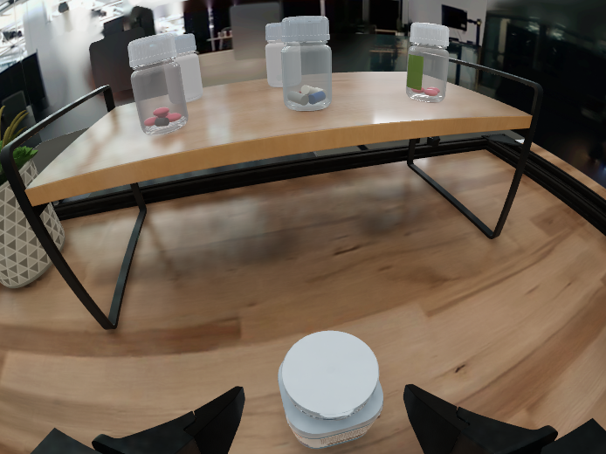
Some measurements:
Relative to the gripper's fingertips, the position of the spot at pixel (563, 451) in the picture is lower.
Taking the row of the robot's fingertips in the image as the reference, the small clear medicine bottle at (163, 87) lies above it.
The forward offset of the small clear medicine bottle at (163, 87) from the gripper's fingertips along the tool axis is 1.8 inches.
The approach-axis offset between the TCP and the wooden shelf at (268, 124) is 2.4 inches.
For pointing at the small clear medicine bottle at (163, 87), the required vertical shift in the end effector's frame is up.
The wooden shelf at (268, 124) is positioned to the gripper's left.
